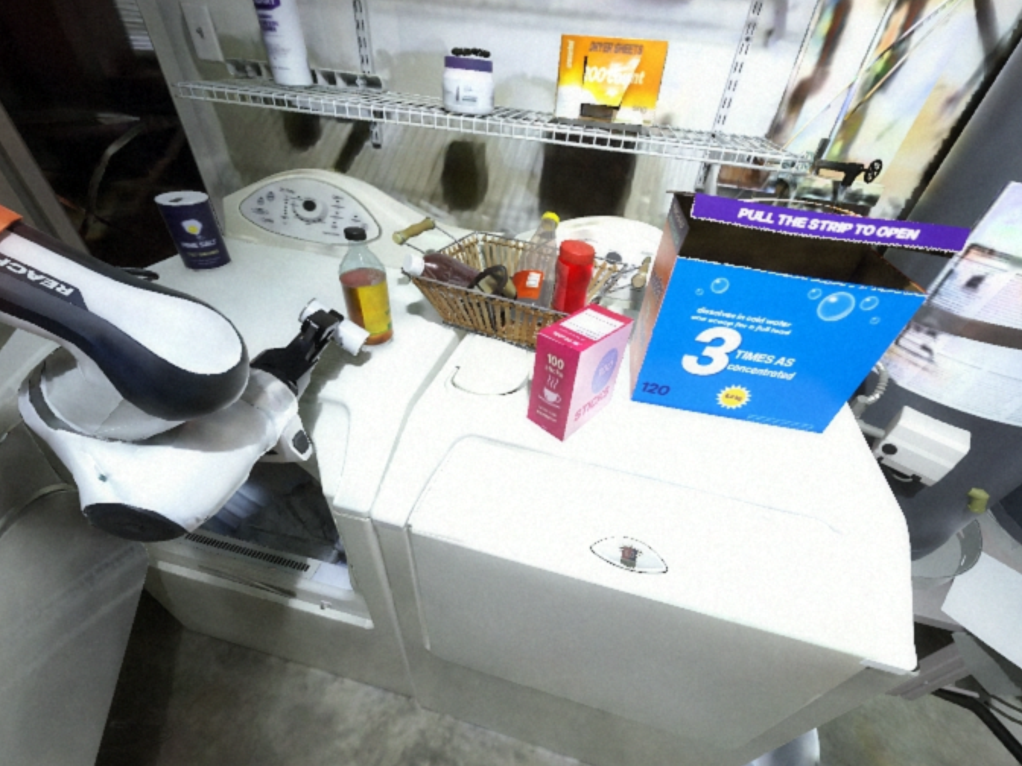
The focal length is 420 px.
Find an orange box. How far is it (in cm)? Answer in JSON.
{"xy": [592, 94], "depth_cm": 73.2}
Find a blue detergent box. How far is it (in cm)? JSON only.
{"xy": [710, 345], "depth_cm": 56.6}
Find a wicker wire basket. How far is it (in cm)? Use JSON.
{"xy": [420, 283], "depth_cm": 72.6}
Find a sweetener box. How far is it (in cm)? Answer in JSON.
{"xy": [560, 380], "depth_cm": 52.8}
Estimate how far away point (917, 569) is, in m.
1.033
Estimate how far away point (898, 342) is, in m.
0.827
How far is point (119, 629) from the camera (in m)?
0.706
